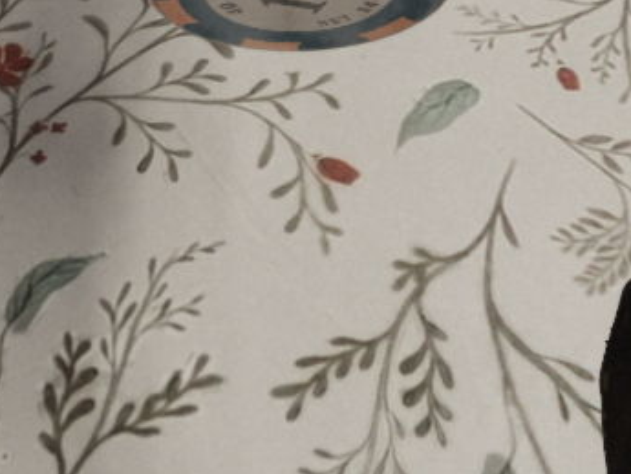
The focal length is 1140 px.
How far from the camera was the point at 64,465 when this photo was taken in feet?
0.743

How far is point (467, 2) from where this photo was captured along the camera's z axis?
1.043 feet

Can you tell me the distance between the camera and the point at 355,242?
0.265m

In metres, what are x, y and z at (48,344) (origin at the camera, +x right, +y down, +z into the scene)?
(-0.057, 0.023, 0.243)

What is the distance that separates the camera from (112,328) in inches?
9.70

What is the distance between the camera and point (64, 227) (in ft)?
0.858

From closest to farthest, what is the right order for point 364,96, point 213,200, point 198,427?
point 198,427 → point 213,200 → point 364,96

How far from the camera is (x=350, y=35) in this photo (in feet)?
0.533

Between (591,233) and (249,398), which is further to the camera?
(591,233)

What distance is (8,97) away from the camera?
0.285 metres

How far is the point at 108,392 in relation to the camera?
237 millimetres

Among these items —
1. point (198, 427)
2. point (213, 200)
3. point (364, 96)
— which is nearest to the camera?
point (198, 427)

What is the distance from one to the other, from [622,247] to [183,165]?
10.6 cm

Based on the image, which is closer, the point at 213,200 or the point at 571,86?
the point at 213,200

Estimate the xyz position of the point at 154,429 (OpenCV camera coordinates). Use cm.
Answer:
(-3.3, 3.9, 23.3)

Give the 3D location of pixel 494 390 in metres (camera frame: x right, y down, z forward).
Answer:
(0.038, 0.033, 0.244)

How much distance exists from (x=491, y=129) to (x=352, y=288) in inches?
2.44

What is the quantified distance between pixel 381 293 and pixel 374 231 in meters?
0.018

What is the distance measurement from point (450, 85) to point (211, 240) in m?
0.080

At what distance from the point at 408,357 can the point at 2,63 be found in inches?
5.18

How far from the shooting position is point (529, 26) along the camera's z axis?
0.314 meters

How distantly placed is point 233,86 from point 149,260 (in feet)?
0.192
